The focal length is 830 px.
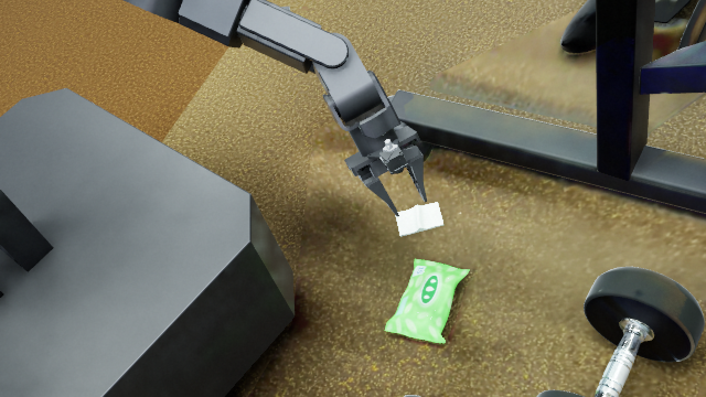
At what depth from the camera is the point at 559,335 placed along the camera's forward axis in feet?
4.020

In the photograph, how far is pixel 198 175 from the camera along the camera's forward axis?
1248 millimetres

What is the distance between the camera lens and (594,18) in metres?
1.550

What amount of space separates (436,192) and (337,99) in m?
0.407

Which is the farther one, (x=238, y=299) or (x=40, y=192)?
(x=40, y=192)

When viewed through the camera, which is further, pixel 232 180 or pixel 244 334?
pixel 232 180

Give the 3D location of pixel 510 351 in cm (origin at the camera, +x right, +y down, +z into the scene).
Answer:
(23.3, 22.6, 122.9)

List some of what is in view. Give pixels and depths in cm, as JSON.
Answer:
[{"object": "black dumbbell", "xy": [639, 319], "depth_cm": 110.3}, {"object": "green wet wipe packet", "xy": [432, 314], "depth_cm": 126.4}, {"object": "white rectangular sheet", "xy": [432, 216], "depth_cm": 141.2}]

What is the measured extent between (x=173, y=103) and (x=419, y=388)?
0.871 meters

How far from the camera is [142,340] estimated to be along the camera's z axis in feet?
3.559

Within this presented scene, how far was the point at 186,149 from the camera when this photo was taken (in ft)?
5.480

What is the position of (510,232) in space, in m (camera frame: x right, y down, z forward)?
(0.257, 0.055, 1.359)

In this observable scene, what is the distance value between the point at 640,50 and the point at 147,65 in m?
1.143

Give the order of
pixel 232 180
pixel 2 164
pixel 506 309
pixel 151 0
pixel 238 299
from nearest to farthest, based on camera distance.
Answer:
pixel 151 0 < pixel 238 299 < pixel 506 309 < pixel 2 164 < pixel 232 180

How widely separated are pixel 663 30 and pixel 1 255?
3.992ft

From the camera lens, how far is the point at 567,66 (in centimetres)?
155.6

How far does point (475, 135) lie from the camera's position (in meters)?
1.418

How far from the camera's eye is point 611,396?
1065 mm
